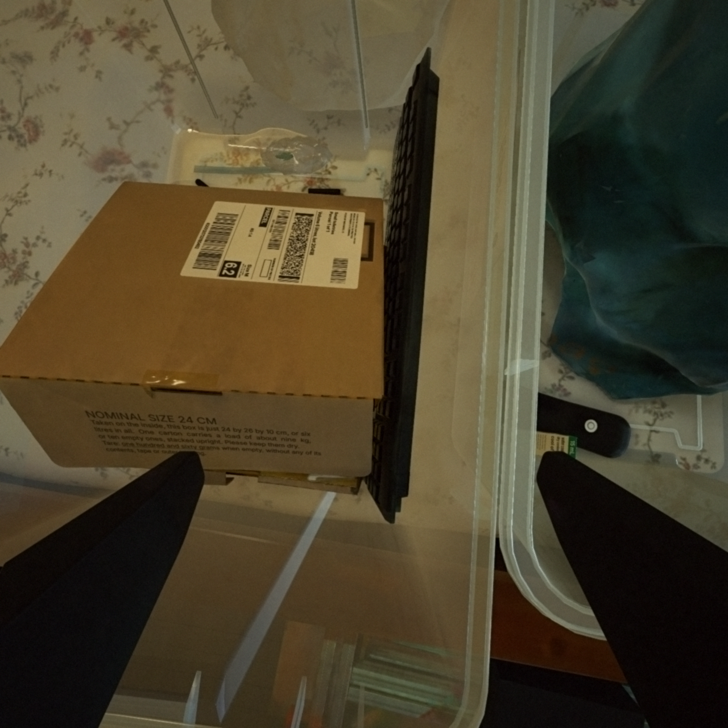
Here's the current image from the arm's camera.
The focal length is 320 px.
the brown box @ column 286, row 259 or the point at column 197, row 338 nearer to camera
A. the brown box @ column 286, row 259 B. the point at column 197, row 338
B.
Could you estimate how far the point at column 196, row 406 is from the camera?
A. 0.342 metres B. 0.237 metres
B.
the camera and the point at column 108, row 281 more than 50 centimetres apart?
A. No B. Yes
A.
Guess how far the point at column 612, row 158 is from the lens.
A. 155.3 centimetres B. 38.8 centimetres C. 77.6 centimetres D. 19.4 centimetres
D.
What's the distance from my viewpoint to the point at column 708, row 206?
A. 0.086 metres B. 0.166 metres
B.
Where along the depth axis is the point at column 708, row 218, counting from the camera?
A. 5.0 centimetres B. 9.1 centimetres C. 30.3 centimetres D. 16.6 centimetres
D.
